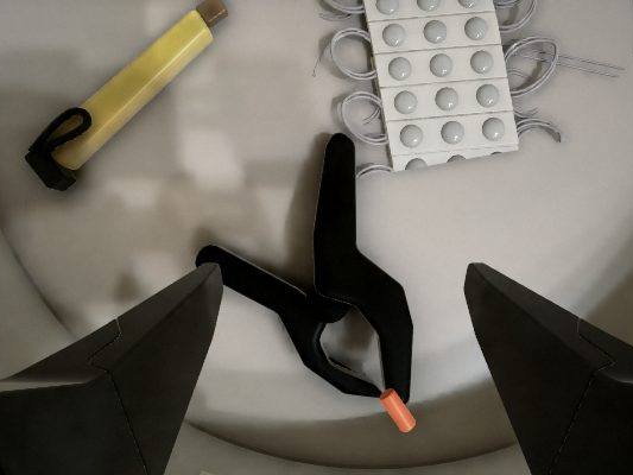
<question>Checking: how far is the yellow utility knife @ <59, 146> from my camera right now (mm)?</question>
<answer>around 232 millimetres</answer>
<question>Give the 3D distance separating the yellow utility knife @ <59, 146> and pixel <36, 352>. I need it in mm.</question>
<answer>around 113 millimetres</answer>
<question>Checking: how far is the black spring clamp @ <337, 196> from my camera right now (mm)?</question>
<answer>around 213 millimetres</answer>
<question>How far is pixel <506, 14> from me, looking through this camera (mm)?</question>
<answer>around 242 millimetres</answer>
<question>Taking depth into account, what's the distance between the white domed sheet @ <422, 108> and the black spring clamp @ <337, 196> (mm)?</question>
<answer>around 78 millimetres</answer>
